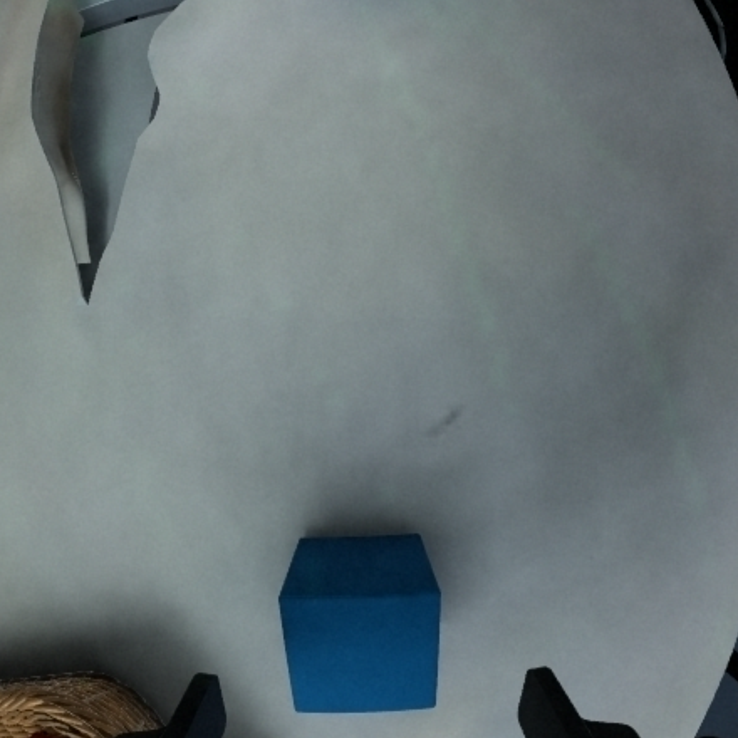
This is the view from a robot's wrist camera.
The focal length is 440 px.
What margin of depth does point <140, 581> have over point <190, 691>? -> approximately 8.0 centimetres
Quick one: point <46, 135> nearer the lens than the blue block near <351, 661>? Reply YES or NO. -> NO
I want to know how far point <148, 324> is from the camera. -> approximately 16.4 centimetres
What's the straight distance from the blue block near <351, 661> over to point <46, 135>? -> approximately 25.2 centimetres
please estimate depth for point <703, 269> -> approximately 16.9 centimetres
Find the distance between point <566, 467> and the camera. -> approximately 16.7 centimetres
